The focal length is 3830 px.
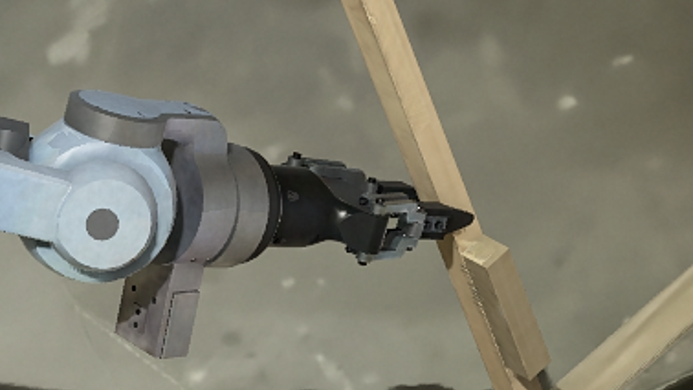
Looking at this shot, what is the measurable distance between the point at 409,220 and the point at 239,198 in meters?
0.144

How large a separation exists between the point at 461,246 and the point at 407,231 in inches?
2.98

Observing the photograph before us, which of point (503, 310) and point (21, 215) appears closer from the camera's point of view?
point (21, 215)

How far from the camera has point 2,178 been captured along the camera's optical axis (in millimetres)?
2115

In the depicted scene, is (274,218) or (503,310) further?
(503,310)

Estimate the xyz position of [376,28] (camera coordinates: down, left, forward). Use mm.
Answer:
(-99, -18, 2263)

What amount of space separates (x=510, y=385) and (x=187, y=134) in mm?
381

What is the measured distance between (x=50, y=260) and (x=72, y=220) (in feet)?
0.122

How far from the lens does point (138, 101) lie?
2171 millimetres

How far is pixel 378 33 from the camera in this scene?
2.266 meters

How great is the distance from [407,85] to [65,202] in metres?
0.269

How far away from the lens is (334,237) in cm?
228.3

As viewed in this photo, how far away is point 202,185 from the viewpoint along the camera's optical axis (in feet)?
7.176

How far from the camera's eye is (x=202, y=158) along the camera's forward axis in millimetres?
2197

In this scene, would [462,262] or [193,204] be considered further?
[462,262]

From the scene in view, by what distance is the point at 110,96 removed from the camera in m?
2.163

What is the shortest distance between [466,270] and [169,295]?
0.840ft

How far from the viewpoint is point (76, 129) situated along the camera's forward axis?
2147mm

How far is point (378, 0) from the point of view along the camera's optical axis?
2255 millimetres

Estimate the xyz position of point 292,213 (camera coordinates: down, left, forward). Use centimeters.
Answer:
(1.1, 3.2, 225.5)

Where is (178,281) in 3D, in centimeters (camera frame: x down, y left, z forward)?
(5.0, 9.7, 221.7)
